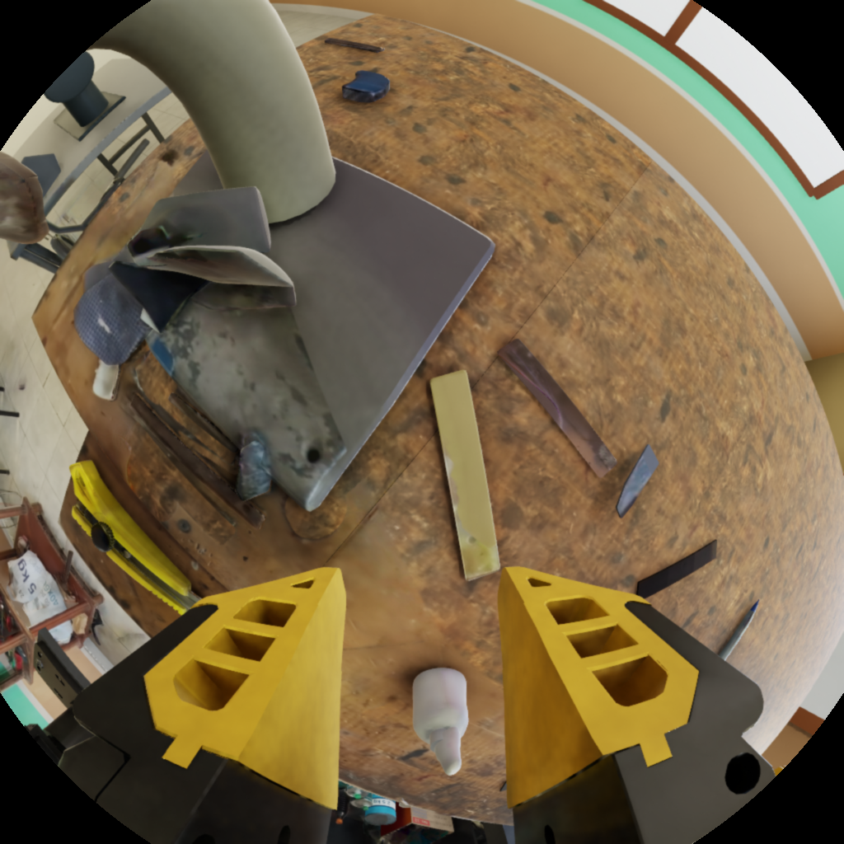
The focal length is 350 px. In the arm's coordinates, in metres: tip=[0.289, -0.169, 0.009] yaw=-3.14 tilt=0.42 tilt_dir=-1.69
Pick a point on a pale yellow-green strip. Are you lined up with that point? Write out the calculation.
Pale yellow-green strip: at (469, 527)
Spot straight below the gripper: (412, 510)
Gap right in the image ≈ 0.028 m
Gap up in the image ≈ -0.009 m
Image right, in the arm's axes = (cos(yaw), sin(yaw)) = (cos(-3.14), sin(-3.14)) = (-1.000, -0.002)
Image up, in the arm's axes = (-sin(yaw), cos(yaw)) = (0.002, -1.000)
Move = gap right × image right + gap up × image up = 0.028 × (-1.000, -0.002) + (-0.009) × (0.002, -1.000) = (-0.028, 0.009) m
Target = tip + move = (0.289, -0.169) + (-0.028, 0.009) = (0.261, -0.160) m
Distance to move = √((-0.028)² + 0.009²) = 0.029 m
Lined up (within 0.02 m)? 0.029 ≥ 0.02, so no
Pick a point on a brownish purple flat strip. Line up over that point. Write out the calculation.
Brownish purple flat strip: at (546, 384)
Spot straight below the gripper: (412, 510)
Gap right in the image ≈ 0.070 m
Gap up in the image ≈ 0.063 m
Image right, in the arm's axes = (cos(yaw), sin(yaw)) = (cos(-3.14), sin(-3.14)) = (-1.000, -0.002)
Image up, in the arm's axes = (-sin(yaw), cos(yaw)) = (0.002, -1.000)
Move = gap right × image right + gap up × image up = 0.070 × (-1.000, -0.002) + 0.063 × (0.002, -1.000) = (-0.070, -0.063) m
Target = tip + move = (0.289, -0.169) + (-0.070, -0.063) = (0.219, -0.232) m
Distance to move = √((-0.070)² + (-0.063)²) = 0.094 m
Lined up before moving (within 0.02 m)? 0.094 ≥ 0.02, so no
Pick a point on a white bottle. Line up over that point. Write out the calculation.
White bottle: at (447, 689)
Spot straight below the gripper: (412, 510)
Gap right in the image ≈ 0.017 m
Gap up in the image ≈ -0.096 m
Image right, in the arm's axes = (cos(yaw), sin(yaw)) = (cos(-3.14), sin(-3.14)) = (-1.000, -0.002)
Image up, in the arm's axes = (-sin(yaw), cos(yaw)) = (0.002, -1.000)
Move = gap right × image right + gap up × image up = 0.017 × (-1.000, -0.002) + (-0.096) × (0.002, -1.000) = (-0.017, 0.096) m
Target = tip + move = (0.289, -0.169) + (-0.017, 0.096) = (0.272, -0.073) m
Distance to move = √((-0.017)² + 0.096²) = 0.097 m
Lined up before moving (within 0.02 m)? 0.097 ≥ 0.02, so no
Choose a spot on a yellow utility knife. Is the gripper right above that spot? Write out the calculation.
Yellow utility knife: at (147, 569)
Spot straight below the gripper: (412, 510)
Gap right in the image ≈ -0.172 m
Gap up in the image ≈ -0.052 m
Image right, in the arm's axes = (cos(yaw), sin(yaw)) = (cos(-3.14), sin(-3.14)) = (-1.000, -0.002)
Image up, in the arm's axes = (-sin(yaw), cos(yaw)) = (0.002, -1.000)
Move = gap right × image right + gap up × image up = -0.172 × (-1.000, -0.002) + (-0.052) × (0.002, -1.000) = (0.172, 0.052) m
Target = tip + move = (0.289, -0.169) + (0.172, 0.052) = (0.461, -0.117) m
Distance to move = √(0.172² + 0.052²) = 0.180 m
Lined up (within 0.02 m)? 0.180 ≥ 0.02, so no
